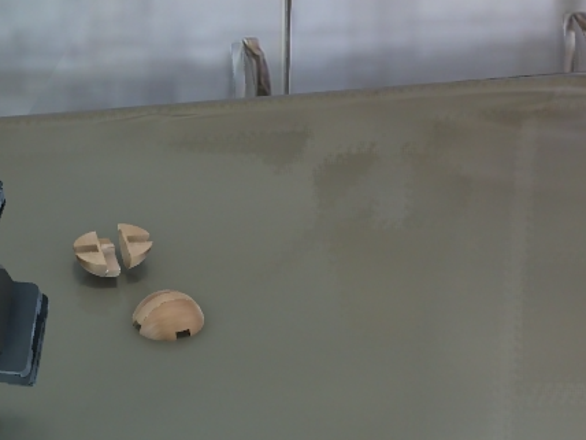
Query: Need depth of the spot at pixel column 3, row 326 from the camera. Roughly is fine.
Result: around 133 cm
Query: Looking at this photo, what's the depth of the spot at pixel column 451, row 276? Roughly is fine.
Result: around 166 cm
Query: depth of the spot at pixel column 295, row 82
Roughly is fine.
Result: around 214 cm
